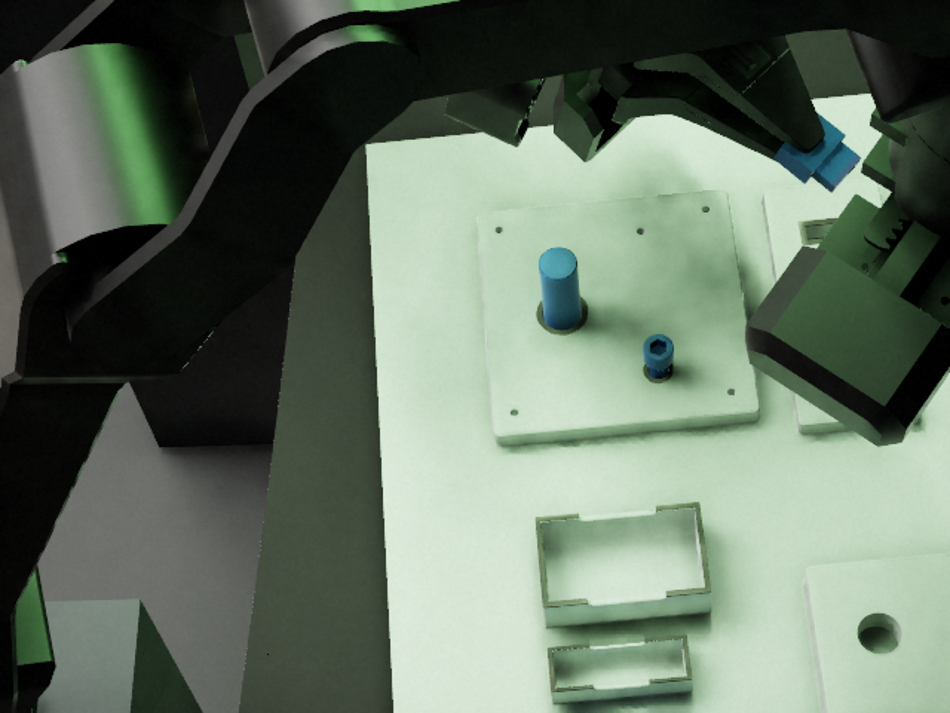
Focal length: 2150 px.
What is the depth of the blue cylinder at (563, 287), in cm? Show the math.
Actual span ~ 1.5 cm
Opposite edges: (541, 289), (578, 286)
Span in pixels = sqrt((578 - 541)**2 + (289 - 286)**2) = 37 px
Depth = focal length * actual span / span in pixels = 2150 * 1.5 / 37 = 87.2 cm
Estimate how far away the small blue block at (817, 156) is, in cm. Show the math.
Actual span ~ 2.4 cm
Opposite edges: (798, 178), (841, 131)
Span in pixels = sqrt((841 - 798)**2 + (178 - 131)**2) = 64 px
Depth = focal length * actual span / span in pixels = 2150 * 2.4 / 64 = 80.6 cm
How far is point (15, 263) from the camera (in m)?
0.544
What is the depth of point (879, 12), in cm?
54.8
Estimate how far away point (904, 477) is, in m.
0.873
